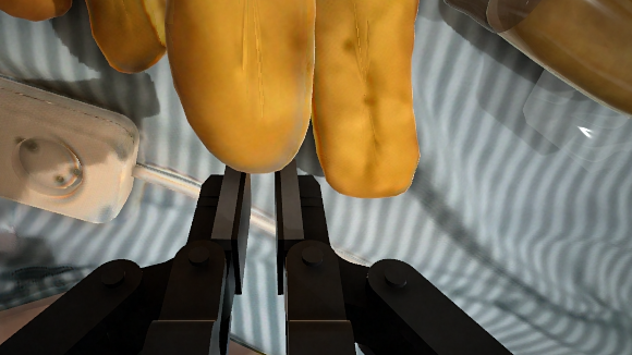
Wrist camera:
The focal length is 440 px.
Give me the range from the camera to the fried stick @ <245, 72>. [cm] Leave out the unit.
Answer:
10.2
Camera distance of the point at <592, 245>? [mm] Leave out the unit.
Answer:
285
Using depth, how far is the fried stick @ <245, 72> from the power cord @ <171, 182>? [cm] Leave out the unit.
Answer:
14.7
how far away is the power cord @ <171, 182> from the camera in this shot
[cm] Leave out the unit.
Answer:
23.3
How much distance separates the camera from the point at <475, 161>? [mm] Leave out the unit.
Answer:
252
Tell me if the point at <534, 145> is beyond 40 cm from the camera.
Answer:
No
